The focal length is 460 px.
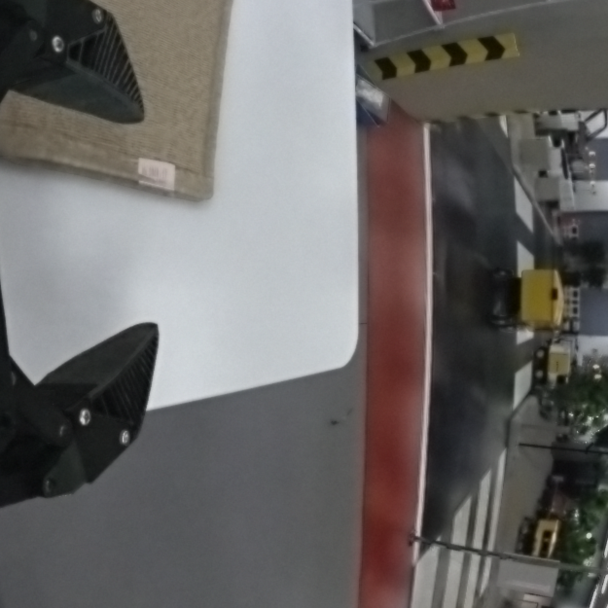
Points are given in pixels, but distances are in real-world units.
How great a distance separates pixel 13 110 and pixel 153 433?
3.675ft

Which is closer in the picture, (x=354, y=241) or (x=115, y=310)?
(x=115, y=310)

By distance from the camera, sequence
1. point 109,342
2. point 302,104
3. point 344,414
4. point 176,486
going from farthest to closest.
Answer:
point 344,414
point 176,486
point 302,104
point 109,342

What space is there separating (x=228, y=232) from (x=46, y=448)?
24.4 cm

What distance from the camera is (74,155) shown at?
0.223 m

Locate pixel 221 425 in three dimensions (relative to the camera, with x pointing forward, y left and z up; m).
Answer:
(1.399, 0.262, -0.379)

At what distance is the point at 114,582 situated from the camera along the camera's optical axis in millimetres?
1023

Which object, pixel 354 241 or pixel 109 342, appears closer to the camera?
pixel 109 342

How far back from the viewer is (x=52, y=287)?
0.731 feet

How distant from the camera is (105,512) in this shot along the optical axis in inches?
40.70

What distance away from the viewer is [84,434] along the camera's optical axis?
119 mm

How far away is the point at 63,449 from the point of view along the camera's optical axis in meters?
0.109

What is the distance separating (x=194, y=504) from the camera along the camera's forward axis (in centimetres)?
128.8

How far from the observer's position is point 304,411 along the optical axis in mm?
1774

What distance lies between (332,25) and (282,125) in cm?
17.6

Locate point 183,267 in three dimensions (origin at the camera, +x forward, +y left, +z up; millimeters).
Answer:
(300, 80, 25)

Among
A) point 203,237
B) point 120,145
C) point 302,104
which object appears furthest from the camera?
point 302,104

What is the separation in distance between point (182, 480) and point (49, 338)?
117.1 cm

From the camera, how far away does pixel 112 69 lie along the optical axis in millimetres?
134

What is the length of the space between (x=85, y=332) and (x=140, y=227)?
0.241ft

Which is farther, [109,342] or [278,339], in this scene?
[278,339]

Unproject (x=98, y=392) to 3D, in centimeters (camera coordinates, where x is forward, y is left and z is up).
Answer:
(12.8, 6.2, -2.6)

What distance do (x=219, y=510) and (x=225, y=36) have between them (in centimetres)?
138.7
